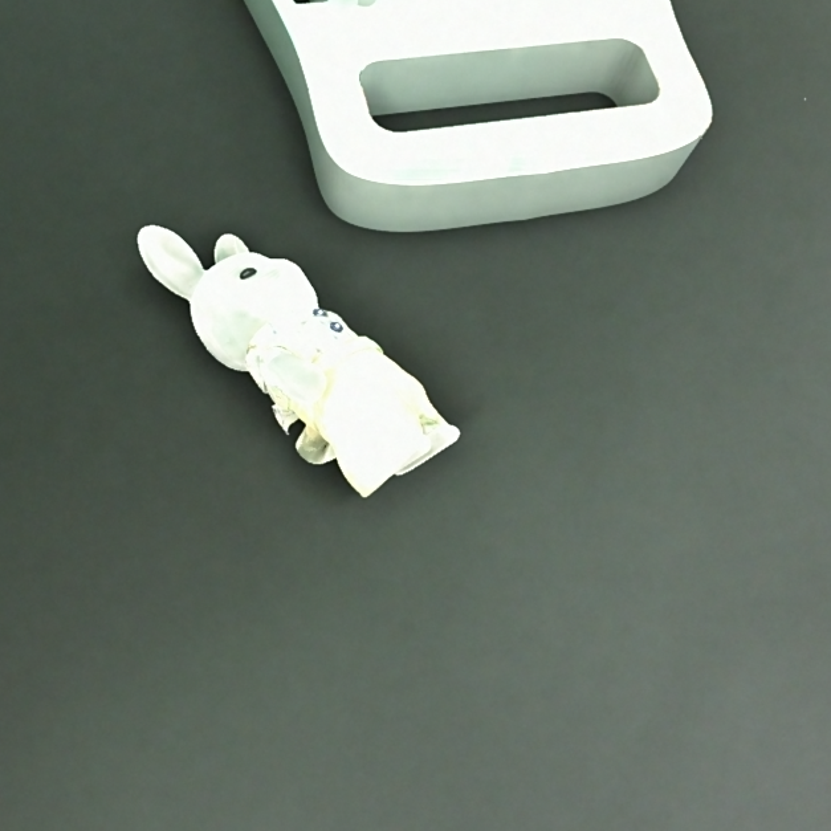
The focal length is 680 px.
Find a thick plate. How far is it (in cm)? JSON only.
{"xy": [469, 35], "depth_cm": 21.7}
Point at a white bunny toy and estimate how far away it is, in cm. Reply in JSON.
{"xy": [314, 354], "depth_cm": 17.0}
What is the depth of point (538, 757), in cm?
17.6
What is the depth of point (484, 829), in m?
0.170
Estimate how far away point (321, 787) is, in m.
0.169
